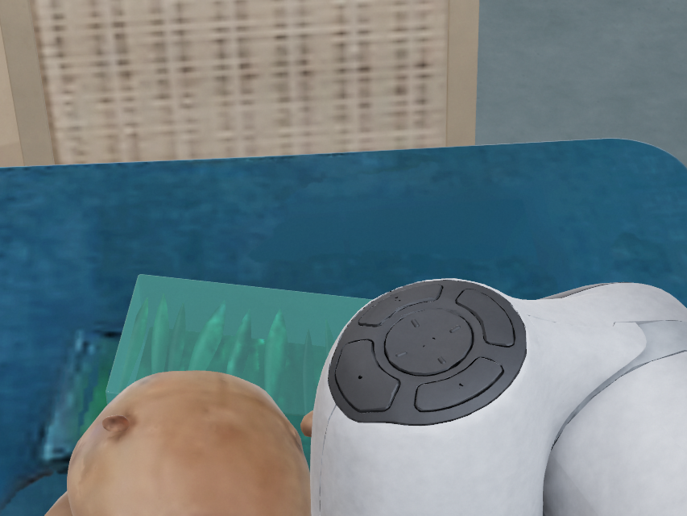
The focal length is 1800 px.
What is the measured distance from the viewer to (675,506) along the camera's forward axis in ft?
2.04

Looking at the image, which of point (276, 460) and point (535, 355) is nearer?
point (535, 355)

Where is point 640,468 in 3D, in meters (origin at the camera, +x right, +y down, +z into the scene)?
(0.105, 0.075, 0.637)

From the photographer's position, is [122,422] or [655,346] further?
[122,422]

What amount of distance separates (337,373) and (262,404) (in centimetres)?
29.9

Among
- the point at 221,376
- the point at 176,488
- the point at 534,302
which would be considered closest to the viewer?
the point at 534,302

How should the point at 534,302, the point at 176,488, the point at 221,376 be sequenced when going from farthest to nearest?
the point at 221,376
the point at 176,488
the point at 534,302

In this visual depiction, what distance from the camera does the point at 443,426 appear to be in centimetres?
60.9

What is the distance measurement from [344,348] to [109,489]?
282 millimetres

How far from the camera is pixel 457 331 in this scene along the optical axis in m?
0.63

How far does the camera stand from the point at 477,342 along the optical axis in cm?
62.7

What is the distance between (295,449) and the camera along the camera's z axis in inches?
36.40

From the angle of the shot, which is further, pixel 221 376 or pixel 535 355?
pixel 221 376

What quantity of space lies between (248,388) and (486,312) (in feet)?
1.06

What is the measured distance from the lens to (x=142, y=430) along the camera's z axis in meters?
0.90

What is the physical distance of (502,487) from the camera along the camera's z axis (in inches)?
24.81

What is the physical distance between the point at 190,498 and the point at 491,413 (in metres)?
0.30

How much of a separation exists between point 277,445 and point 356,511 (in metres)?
0.28

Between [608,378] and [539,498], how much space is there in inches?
2.02

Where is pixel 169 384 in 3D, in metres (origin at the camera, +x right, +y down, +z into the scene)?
(-0.090, 0.065, 0.927)

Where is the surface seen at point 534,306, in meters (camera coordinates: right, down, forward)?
(0.070, 0.018, 0.658)

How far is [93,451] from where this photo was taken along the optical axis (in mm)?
904

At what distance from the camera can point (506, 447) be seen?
0.62 m
